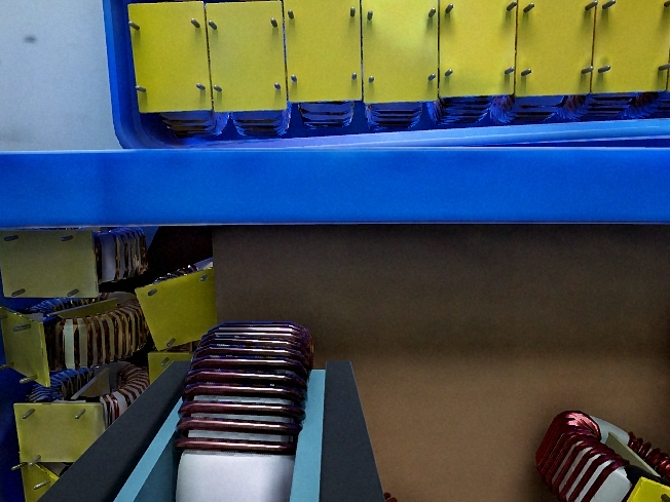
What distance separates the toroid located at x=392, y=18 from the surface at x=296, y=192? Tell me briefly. They're about 5.8 centimeters apart.
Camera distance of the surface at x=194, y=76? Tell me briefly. 11.6 centimeters from the camera.
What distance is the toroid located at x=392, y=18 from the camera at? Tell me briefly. The depth is 11.3 centimeters.
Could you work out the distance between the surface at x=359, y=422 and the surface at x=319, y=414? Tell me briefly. 0.6 centimeters or so.
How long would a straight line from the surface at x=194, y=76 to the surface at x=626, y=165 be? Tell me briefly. I'd say 9.4 centimeters.
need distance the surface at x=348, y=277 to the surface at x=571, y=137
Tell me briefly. It comes to 6.2 centimeters.
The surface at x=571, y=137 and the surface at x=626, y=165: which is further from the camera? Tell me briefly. I think the surface at x=571, y=137.
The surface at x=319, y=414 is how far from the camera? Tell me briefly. The camera is 6.5 centimeters from the surface at x=319, y=414.
